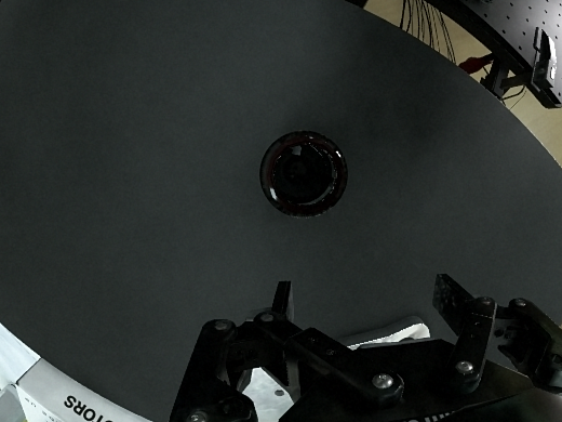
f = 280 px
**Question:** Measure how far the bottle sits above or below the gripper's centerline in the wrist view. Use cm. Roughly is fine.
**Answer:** In the eye-in-hand camera, the up/down gap between the gripper's aim and the bottle is 5 centimetres up.

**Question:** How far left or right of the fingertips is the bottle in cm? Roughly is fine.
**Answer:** The left/right displacement of the bottle relative to the tool tip is 4 centimetres to the left.

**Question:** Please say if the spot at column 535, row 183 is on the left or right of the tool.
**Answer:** To grasp the spot at column 535, row 183, the jaws have to slide right.

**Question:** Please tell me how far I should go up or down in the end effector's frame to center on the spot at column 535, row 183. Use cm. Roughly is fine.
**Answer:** The up/down move of the end effector in its own frame that lines it up with the spot at column 535, row 183 is 7 centimetres up.

